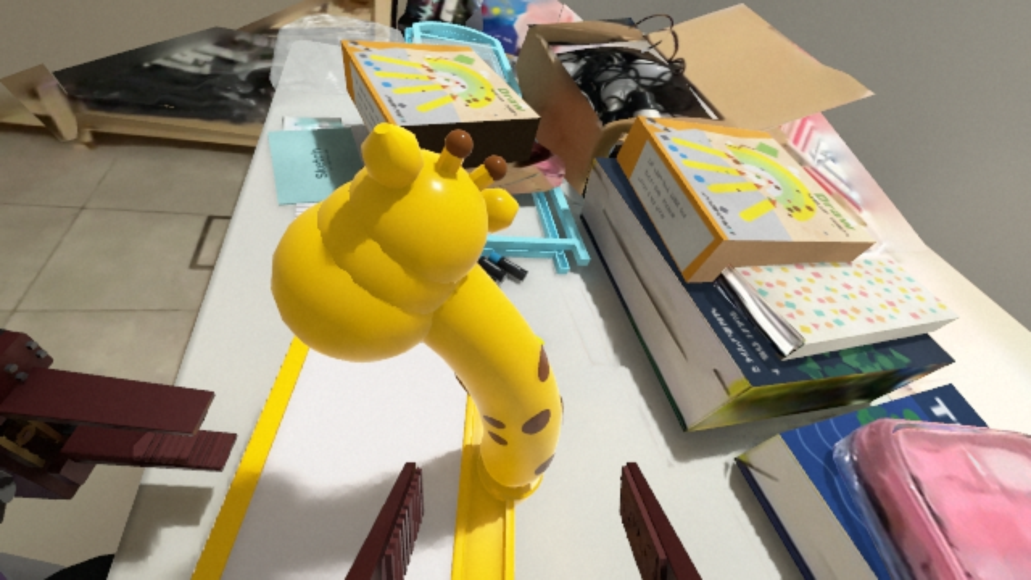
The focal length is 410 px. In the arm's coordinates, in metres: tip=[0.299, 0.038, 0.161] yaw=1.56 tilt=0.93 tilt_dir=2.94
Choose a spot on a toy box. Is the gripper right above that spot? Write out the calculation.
Toy box: at (716, 219)
Spot straight below the gripper: (478, 532)
Error right in the picture ≈ 0.191 m
Error up in the picture ≈ 0.242 m
Picture right, in the arm's axes = (cos(yaw), sin(yaw)) = (cos(1.56), sin(1.56)) = (0.011, 1.000)
Picture up, in the arm's axes = (-sin(yaw), cos(yaw)) = (-1.000, 0.011)
Move = error right · picture right + error up · picture up = 0.191 · (0.011, 1.000) + 0.242 · (-1.000, 0.011) = (-0.240, 0.194) m
New position = tip + move = (0.299, 0.038) + (-0.240, 0.194) = (0.059, 0.232) m
Length of the move = √((-0.240)² + 0.194²) = 0.309 m
Lined up (within 0.02 m)? 0.309 ≥ 0.02, so no
